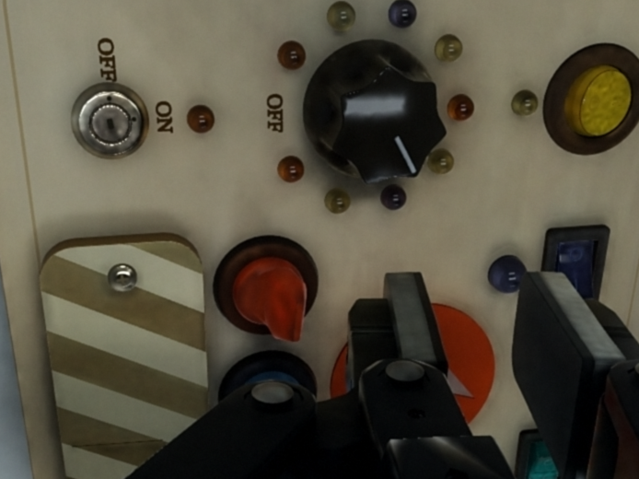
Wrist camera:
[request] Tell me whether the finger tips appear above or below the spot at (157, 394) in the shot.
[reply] Above.
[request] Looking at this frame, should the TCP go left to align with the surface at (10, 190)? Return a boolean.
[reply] True
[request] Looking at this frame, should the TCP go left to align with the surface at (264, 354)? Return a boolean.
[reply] True
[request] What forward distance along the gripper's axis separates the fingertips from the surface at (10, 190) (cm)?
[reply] 1.8 cm.
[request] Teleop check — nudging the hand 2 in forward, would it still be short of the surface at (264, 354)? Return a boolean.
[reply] False
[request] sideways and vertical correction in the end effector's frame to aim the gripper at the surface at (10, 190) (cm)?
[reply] Left by 8.7 cm / up by 2.0 cm.
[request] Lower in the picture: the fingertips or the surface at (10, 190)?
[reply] The fingertips.
